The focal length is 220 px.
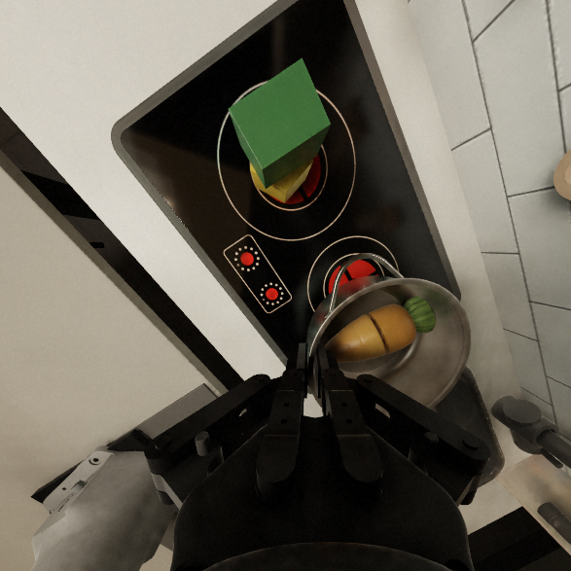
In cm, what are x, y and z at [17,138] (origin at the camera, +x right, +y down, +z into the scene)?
(-66.6, -34.4, 70.2)

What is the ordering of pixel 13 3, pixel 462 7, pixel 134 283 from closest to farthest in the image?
pixel 462 7, pixel 13 3, pixel 134 283

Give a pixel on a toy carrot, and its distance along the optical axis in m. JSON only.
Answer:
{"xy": [368, 337], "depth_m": 0.153}

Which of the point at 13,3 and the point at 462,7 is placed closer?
the point at 462,7

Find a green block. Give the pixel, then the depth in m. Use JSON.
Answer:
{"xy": [267, 115], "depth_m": 0.113}

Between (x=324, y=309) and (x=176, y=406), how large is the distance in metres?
0.334

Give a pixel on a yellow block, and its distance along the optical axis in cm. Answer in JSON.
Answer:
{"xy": [281, 189], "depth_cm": 15.5}

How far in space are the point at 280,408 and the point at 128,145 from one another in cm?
20.7

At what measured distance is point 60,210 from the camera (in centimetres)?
41.8

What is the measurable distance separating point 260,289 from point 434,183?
18.1 centimetres

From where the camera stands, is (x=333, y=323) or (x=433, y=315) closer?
(x=433, y=315)

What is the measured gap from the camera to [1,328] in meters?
0.327

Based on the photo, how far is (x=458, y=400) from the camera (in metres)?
0.256

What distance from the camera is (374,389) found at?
9.7 centimetres

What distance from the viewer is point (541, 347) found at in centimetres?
18.2

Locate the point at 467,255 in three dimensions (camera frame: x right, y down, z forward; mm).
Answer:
(184, -25, 205)

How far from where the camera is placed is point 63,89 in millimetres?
184

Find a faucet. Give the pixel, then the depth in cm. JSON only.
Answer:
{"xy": [521, 422], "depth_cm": 19.4}

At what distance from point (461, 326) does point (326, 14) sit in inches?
9.15

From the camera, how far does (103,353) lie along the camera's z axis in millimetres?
336

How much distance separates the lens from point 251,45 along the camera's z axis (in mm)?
180
